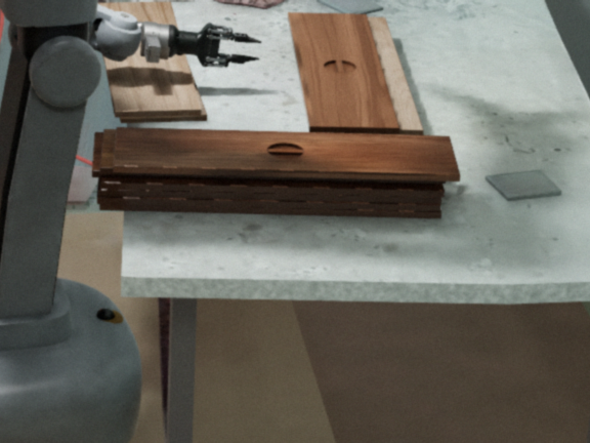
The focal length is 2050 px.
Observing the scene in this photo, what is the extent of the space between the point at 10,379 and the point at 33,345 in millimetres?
118

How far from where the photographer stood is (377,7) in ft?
16.190

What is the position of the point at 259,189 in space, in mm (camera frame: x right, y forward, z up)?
(-67, 3871, 61)

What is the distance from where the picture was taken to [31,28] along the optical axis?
4076 millimetres

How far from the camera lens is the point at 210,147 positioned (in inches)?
153.97

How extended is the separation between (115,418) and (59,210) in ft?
1.508

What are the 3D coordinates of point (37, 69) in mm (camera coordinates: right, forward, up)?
(-508, 4032, 300)

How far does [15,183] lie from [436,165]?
0.880 m

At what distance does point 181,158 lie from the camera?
385.8cm

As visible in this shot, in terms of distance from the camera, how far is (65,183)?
419.1 centimetres

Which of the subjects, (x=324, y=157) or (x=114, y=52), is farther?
(x=114, y=52)

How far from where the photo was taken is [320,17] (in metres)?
4.660

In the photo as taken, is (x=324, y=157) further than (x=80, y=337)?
No

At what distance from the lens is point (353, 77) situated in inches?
171.08

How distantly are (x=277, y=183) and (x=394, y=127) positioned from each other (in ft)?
1.140

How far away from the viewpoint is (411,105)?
13.985ft

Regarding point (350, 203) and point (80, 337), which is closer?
point (350, 203)
